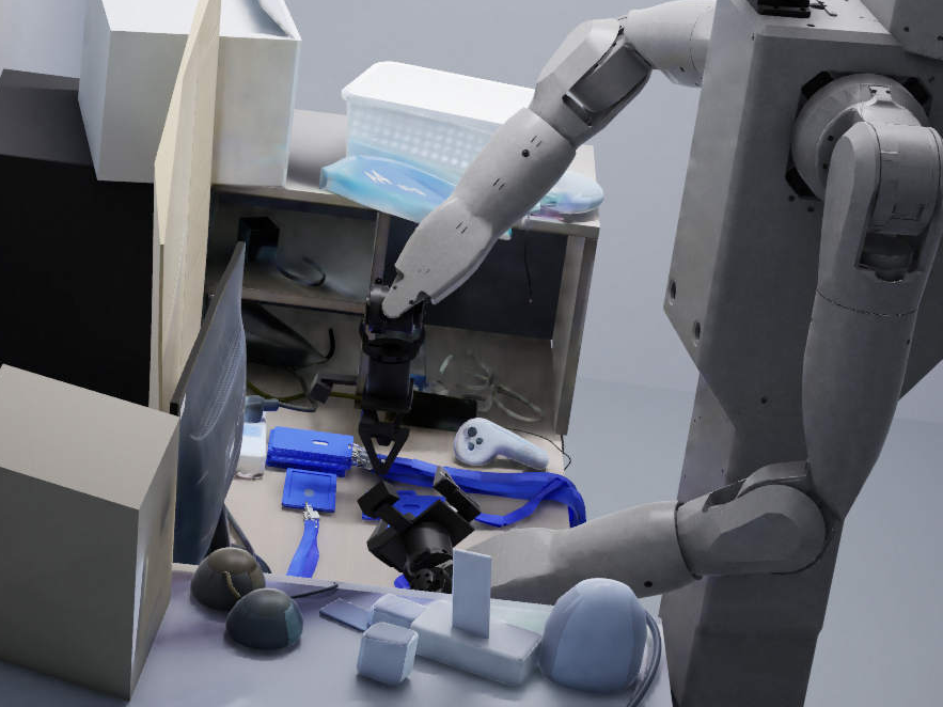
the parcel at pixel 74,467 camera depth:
3.13 m.
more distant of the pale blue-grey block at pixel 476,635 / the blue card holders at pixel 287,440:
The blue card holders.
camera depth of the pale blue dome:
3.26 m.
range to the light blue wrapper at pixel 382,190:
4.50 m.
